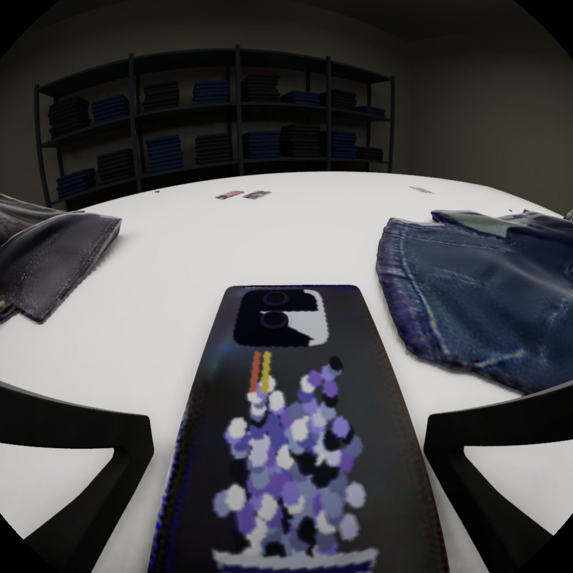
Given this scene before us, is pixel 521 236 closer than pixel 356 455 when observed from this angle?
No

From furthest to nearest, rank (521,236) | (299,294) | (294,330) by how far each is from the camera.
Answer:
(521,236) > (299,294) > (294,330)

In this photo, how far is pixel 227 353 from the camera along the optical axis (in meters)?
0.097

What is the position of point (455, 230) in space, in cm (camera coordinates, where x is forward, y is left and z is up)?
(24.3, -19.6, 6.5)

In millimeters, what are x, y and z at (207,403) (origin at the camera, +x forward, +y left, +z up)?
(76, 27, -40)

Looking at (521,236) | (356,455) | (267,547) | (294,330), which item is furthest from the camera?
(521,236)

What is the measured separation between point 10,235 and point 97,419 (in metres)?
0.306

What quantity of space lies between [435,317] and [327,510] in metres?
0.105

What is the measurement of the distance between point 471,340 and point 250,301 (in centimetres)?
11.7

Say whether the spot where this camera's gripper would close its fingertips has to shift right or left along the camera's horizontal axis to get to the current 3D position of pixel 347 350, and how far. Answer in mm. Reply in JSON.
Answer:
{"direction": "right", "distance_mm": 24}

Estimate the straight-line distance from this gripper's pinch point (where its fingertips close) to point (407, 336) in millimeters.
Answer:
77

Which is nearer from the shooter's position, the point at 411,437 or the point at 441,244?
the point at 411,437

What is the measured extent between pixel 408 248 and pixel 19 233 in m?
0.406

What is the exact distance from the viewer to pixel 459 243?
0.215 m

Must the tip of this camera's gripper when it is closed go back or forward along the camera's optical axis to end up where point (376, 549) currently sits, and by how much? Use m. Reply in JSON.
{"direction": "back", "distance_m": 0.030}

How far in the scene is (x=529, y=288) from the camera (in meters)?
0.118

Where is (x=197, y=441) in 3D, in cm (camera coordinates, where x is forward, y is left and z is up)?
(6.4, 2.7, -4.8)

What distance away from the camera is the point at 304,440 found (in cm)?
6.6

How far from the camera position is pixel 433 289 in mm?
141

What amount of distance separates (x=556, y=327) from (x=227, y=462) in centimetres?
17.9

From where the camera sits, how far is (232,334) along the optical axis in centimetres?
10.7

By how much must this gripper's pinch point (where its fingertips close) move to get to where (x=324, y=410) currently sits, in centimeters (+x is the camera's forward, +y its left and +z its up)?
(1.0, -1.1, 0.8)

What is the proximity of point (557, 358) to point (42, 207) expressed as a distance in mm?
833

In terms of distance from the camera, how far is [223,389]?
0.269ft

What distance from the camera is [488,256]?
0.581ft

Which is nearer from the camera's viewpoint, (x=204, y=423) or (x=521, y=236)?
(x=204, y=423)

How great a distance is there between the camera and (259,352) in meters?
0.098
